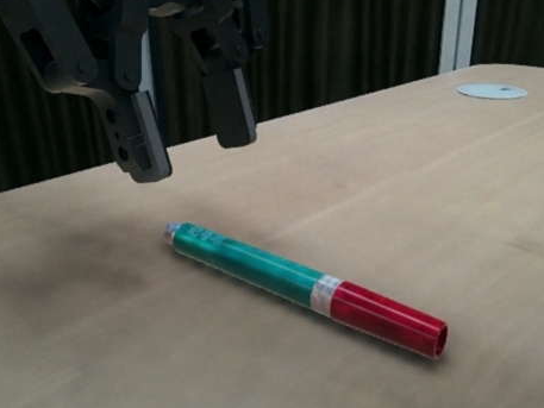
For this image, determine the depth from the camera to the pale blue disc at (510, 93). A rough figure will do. 23 inches.
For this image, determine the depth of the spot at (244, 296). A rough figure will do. 9 inches.
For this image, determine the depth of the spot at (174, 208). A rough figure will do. 13 inches.
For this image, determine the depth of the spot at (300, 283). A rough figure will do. 9 inches.
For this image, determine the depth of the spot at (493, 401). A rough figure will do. 7 inches.
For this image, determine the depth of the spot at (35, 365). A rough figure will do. 8 inches.
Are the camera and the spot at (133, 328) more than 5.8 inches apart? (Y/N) Y.
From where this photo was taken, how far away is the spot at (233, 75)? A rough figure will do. 10 inches.
